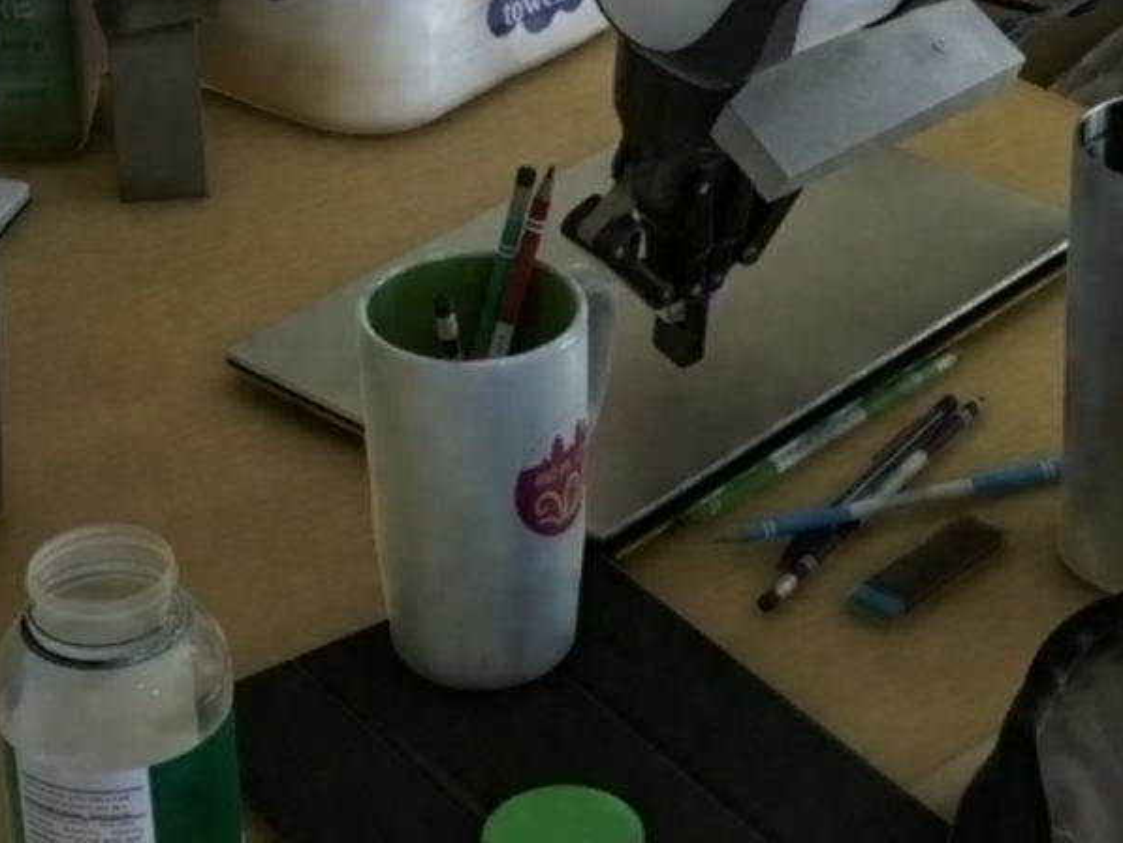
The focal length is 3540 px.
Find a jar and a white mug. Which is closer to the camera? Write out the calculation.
Jar: pixel (128, 761), depth ≈ 115.1 cm
White mug: pixel (480, 443), depth ≈ 128.8 cm
Depths: 115.1 < 128.8
Closer to the camera: jar
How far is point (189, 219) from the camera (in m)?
1.712
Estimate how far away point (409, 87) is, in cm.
177.2
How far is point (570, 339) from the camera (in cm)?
129.0
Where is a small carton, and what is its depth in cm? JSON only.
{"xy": [158, 121], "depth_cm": 170.7}
